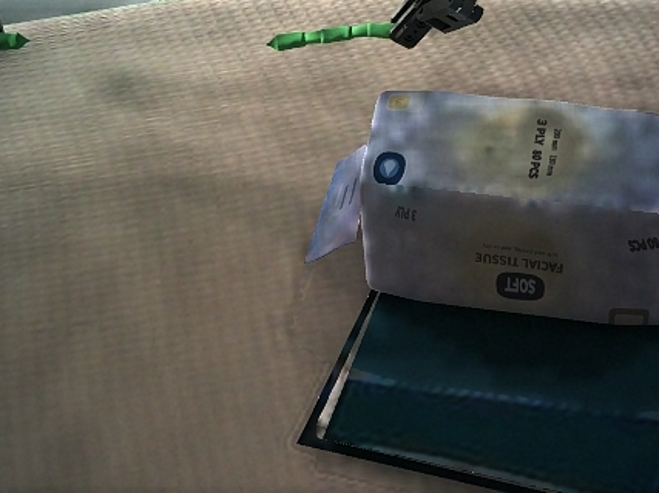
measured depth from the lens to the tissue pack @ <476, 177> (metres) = 0.991
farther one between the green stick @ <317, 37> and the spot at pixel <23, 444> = green stick @ <317, 37>
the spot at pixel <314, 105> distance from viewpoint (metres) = 1.245
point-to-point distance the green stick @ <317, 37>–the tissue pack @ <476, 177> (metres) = 0.286
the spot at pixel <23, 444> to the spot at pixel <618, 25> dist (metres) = 0.575
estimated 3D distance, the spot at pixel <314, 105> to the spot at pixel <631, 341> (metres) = 0.335
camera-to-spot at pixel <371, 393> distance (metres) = 1.027
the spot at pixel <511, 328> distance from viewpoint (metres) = 1.056
